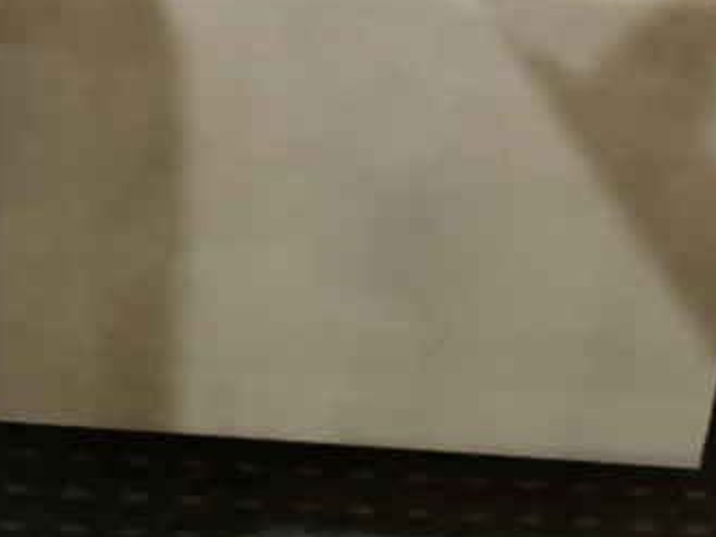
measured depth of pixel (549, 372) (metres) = 1.4
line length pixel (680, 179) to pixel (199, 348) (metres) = 0.2
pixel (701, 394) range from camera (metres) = 1.4
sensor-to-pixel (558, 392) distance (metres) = 1.4
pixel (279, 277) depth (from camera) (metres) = 1.4
